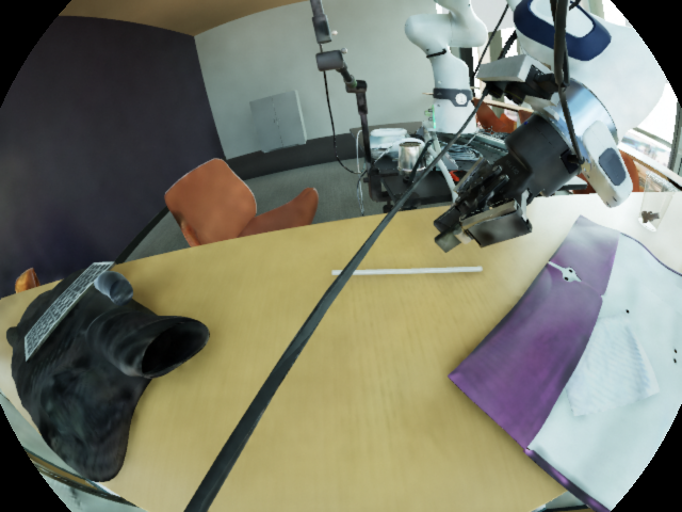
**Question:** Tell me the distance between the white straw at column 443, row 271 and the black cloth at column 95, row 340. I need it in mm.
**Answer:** 480 mm

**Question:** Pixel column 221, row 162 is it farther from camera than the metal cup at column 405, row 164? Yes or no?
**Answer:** Yes

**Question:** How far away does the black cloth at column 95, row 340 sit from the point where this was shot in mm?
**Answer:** 218 mm

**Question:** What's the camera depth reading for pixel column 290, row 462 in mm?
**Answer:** 160 mm

